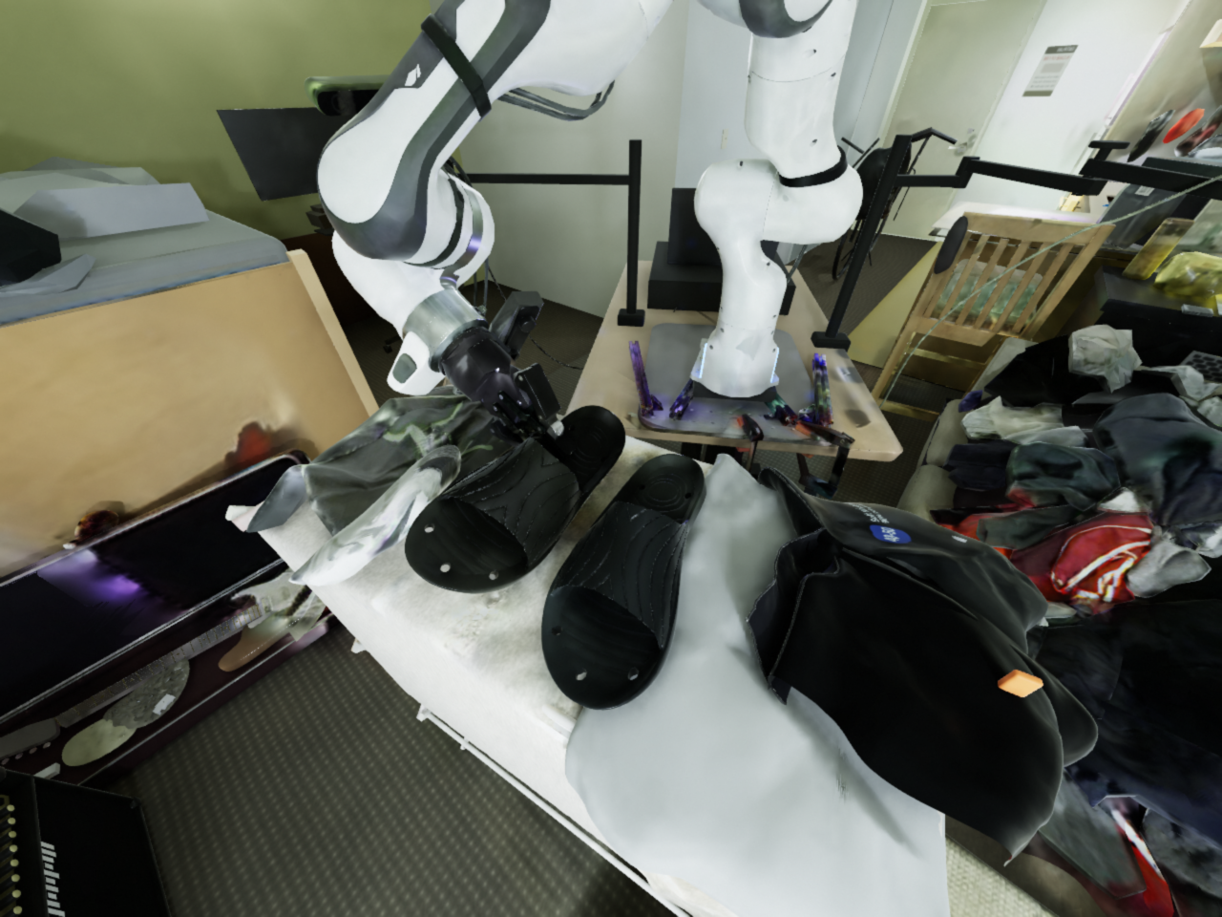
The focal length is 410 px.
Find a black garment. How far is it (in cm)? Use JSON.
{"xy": [961, 699], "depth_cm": 29.9}
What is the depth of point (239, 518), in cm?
48.0
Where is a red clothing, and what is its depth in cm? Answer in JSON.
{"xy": [1096, 580], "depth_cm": 85.3}
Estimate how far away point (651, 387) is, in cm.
95.3
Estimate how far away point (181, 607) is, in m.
1.39
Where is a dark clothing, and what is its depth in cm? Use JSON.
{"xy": [1154, 462], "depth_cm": 92.3}
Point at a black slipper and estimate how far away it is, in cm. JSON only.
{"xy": [470, 528], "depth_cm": 39.6}
